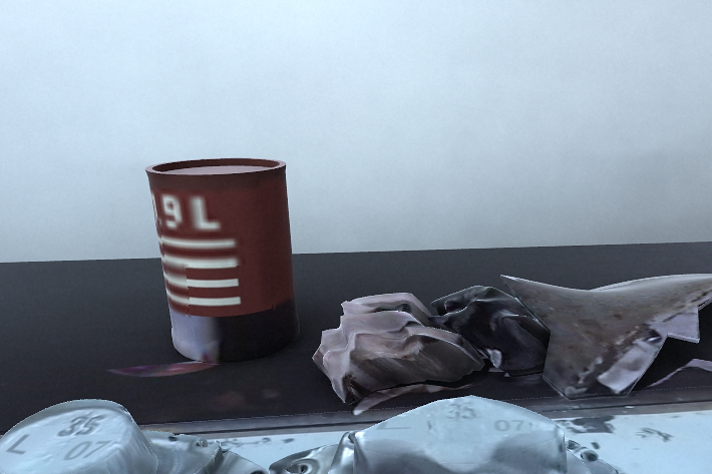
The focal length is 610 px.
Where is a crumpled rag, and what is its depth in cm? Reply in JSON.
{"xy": [393, 352], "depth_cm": 33.4}
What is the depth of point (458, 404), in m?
0.235
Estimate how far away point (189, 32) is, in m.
0.585
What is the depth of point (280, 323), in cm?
40.6
